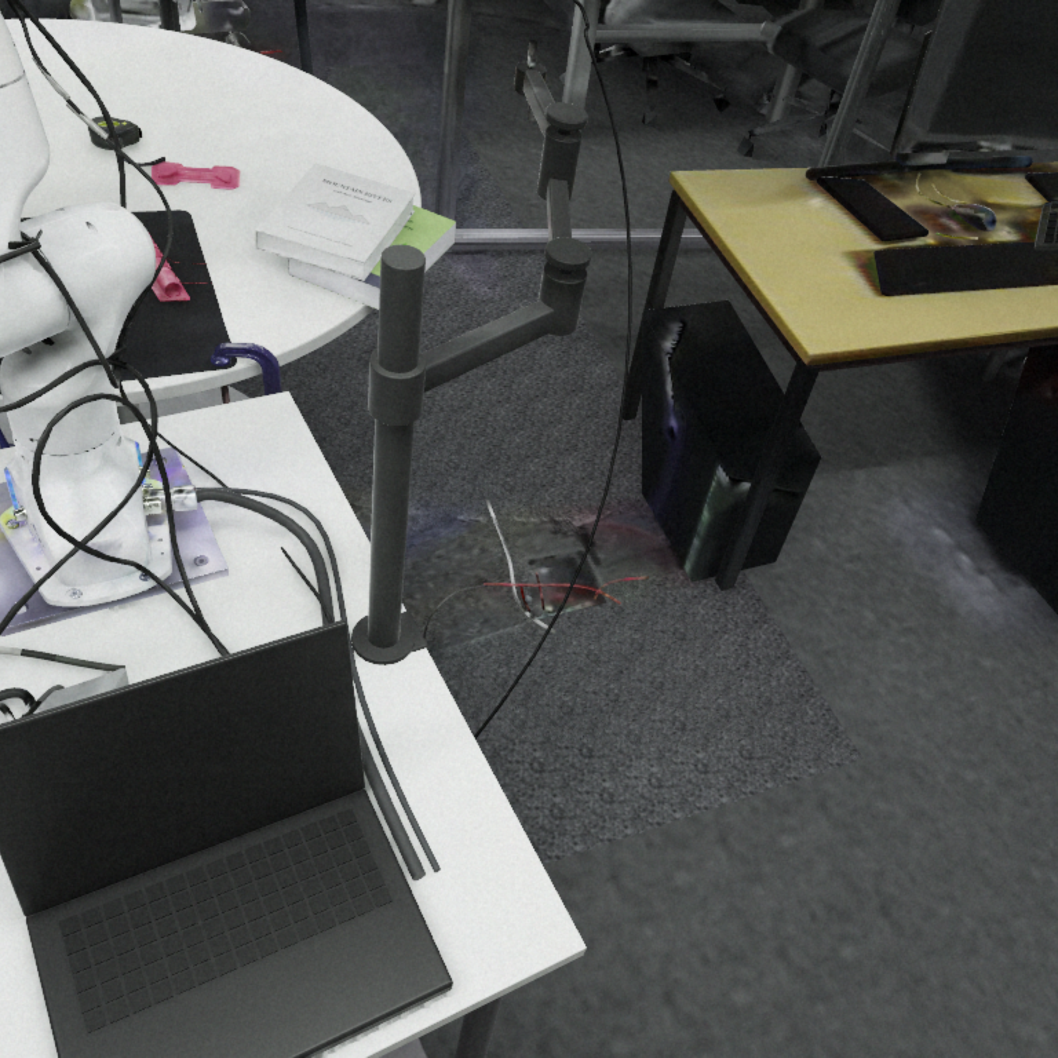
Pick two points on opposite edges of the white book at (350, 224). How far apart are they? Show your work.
True size ≈ 19.3 cm
Edge pixels: (279, 203), (395, 238)
Apparent size = sqrt((395 - 279)^2 + (238 - 203)^2) = 121 px
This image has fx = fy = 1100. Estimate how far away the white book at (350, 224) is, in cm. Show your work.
Depth = focal length * true size / apparent size = 1100 * 19.3 / 121 = 175.5 cm
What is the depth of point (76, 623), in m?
1.26
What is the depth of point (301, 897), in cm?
107.7
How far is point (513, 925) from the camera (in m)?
1.12
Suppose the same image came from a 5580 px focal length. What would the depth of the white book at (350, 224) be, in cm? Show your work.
Depth = focal length * true size / apparent size = 5580 * 19.3 / 121 = 890.0 cm
